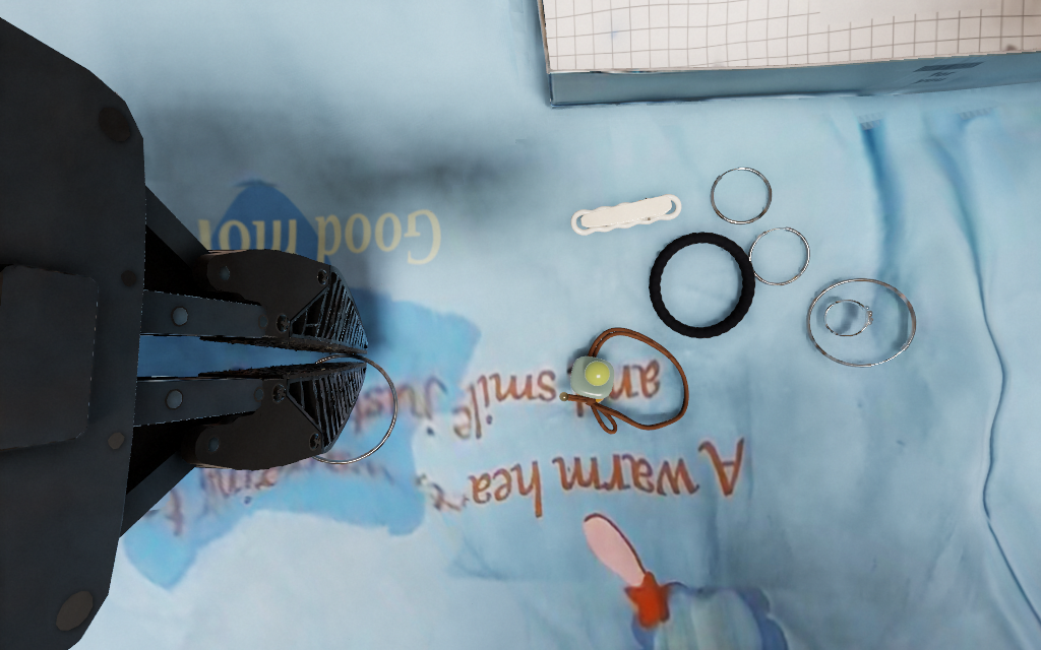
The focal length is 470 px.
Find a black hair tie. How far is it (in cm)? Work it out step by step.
Pixel: (655, 299)
Edge pixels: (648, 285), (755, 285)
Size in pixels = 755 - 648 = 107 px
True size ≈ 5.5 cm
Depth = focal length × true size / size in pixels = 470 × 5.5 / 107 = 24.2 cm
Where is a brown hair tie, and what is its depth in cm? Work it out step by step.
Pixel: (590, 385)
Edge pixels: (586, 355), (678, 420)
Size in pixels = √((678 - 586)² + (420 - 355)²) = 113 px
True size ≈ 5.8 cm
Depth = focal length × true size / size in pixels = 470 × 5.8 / 113 = 24.1 cm
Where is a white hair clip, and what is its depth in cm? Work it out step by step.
Pixel: (622, 218)
Edge pixels: (571, 224), (681, 205)
Size in pixels = √((681 - 571)² + (224 - 205)²) = 112 px
True size ≈ 5.8 cm
Depth = focal length × true size / size in pixels = 470 × 5.8 / 112 = 24.3 cm
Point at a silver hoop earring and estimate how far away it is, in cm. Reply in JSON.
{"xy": [332, 356], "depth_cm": 19.7}
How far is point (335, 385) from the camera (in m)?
0.158
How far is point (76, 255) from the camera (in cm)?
6.2
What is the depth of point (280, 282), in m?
0.126
